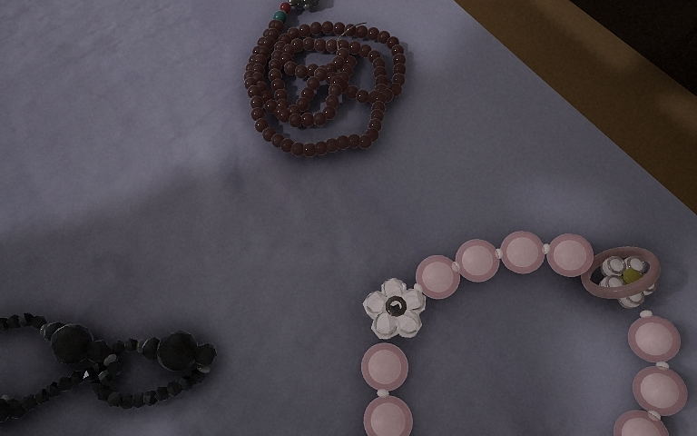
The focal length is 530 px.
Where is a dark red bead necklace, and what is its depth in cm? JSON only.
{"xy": [252, 84], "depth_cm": 18.6}
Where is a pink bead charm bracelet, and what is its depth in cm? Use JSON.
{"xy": [570, 248], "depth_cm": 15.0}
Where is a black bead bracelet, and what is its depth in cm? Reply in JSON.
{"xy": [73, 339], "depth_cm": 14.4}
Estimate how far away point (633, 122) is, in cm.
111.3
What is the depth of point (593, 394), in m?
0.147
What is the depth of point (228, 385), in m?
0.148
